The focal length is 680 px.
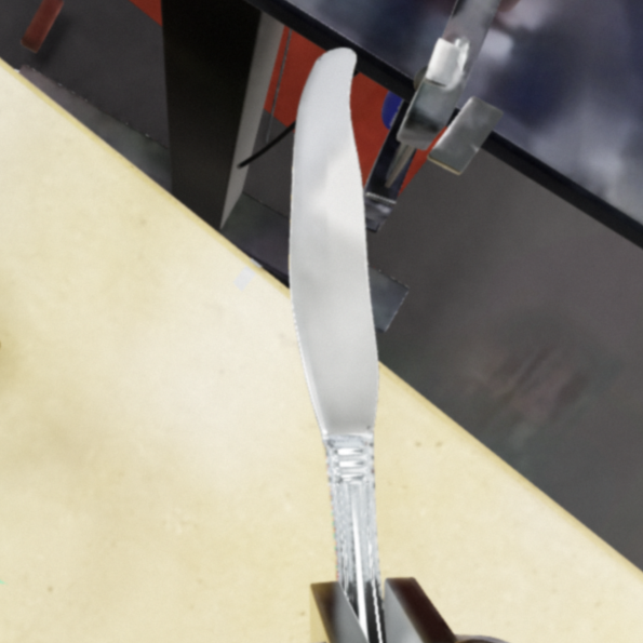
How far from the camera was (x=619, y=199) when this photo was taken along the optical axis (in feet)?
1.071

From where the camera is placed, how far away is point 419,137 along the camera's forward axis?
28.1cm

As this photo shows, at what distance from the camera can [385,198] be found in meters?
0.353

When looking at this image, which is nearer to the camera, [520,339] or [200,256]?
[200,256]

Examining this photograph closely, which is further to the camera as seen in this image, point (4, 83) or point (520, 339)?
point (520, 339)

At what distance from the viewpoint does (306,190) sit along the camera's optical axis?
19.9cm

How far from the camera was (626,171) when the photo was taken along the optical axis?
0.328 m

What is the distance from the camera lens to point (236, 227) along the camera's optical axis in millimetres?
959

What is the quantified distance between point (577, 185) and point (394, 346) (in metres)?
0.740

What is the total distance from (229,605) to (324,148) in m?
0.186

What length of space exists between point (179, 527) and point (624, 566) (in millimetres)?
194

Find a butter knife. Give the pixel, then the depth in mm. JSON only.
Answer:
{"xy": [333, 304], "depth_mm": 187}

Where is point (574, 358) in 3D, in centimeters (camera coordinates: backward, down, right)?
(-110.4, 6.7, 36.6)

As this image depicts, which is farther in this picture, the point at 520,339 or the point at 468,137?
the point at 520,339

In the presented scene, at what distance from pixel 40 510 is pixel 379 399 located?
0.152 metres

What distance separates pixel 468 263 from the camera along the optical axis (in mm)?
1094

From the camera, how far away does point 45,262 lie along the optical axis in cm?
28.0

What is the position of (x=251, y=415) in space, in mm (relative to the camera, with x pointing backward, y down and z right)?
(-287, 41, -31)
